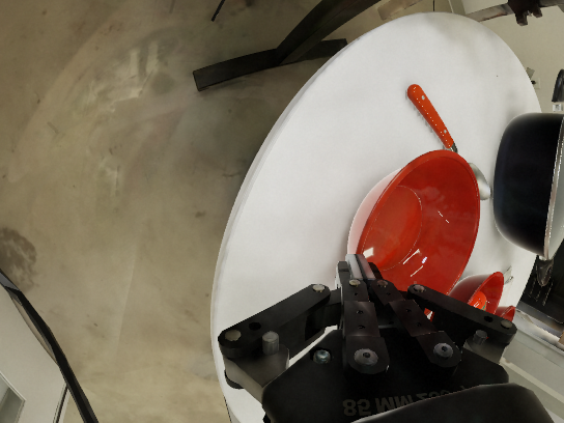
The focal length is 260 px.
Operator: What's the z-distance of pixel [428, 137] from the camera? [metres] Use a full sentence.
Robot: The z-distance from the camera to pixel [428, 137] is 0.235 metres.
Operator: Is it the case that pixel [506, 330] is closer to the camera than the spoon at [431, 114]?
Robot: Yes
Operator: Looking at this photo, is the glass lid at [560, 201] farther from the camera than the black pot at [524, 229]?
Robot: No
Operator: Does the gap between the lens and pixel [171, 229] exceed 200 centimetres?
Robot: No
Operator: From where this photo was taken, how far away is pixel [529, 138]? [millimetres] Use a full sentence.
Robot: The estimated depth of pixel [529, 138] from the camera is 232 millimetres.
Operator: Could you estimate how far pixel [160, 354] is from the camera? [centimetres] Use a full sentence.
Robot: Pixel [160, 354] is at a depth of 96.5 centimetres.
